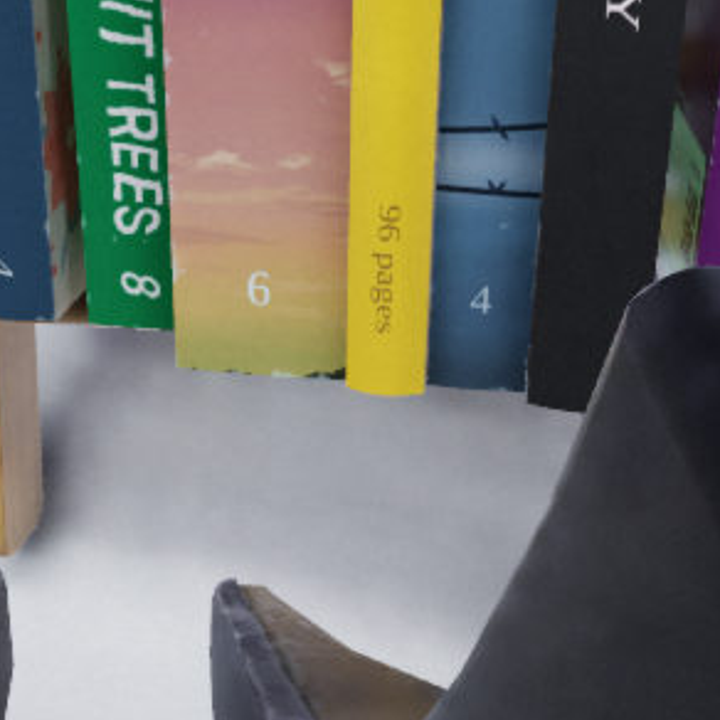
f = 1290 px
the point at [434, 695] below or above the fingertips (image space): Below.
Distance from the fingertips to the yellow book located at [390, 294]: 8 centimeters.
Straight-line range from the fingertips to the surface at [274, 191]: 8 centimeters.
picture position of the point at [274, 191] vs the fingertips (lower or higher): Higher.
